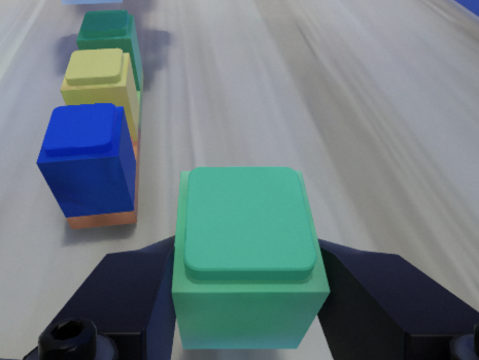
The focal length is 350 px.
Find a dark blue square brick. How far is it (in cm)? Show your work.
Position in the image: (91, 182)
Edge pixels: (80, 104), (91, 215)
Apparent size = sqrt((91 - 80)^2 + (215 - 104)^2) = 112 px
True size ≈ 5.1 cm
Distance = focal length * true size / apparent size = 350 * 5.1 / 112 = 15.9 cm
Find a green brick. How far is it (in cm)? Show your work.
Position in the image: (258, 285)
Edge pixels: (174, 257), (322, 257)
Apparent size = 322 - 174 = 148 px
True size ≈ 3.1 cm
Distance = focal length * true size / apparent size = 350 * 3.1 / 148 = 7.3 cm
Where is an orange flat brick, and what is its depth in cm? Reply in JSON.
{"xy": [96, 222], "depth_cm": 16.6}
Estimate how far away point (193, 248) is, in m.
0.069
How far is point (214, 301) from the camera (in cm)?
7.1
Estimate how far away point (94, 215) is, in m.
0.163
